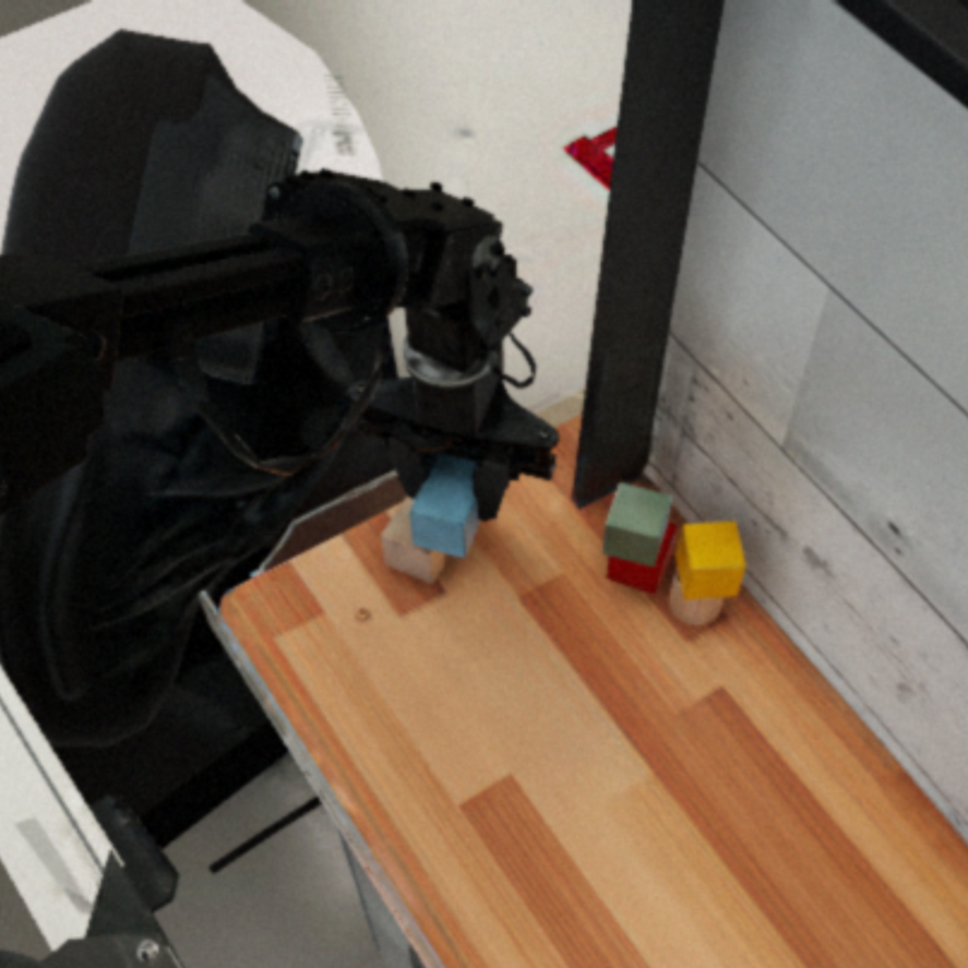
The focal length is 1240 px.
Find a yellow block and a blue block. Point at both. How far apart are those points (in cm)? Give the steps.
Yellow block: at (712, 551), depth ≈ 63.3 cm
Blue block: at (433, 529), depth ≈ 61.3 cm
Difference across the image ≈ 14.0 cm
Depth difference = 63.3 - 61.3 = 2.0 cm
Straight-line distance = √(difference across the image² + depth difference²) = √(14.0² + 2.0²) = 14.1 cm
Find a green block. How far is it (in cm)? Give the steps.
Location: (635, 527)
Edge pixels: (627, 559), (646, 488)
Size in pixels = √((646 - 627)² + (559 - 488)²) = 73 px
Real size ≈ 3.8 cm
Distance from the camera = focal length × real size / size in pixels = 1240 × 3.8 / 73 = 64.5 cm
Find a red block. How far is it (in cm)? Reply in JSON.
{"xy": [644, 582], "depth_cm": 67.8}
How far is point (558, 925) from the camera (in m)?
0.583
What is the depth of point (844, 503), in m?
0.571
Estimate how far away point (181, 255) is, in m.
0.354
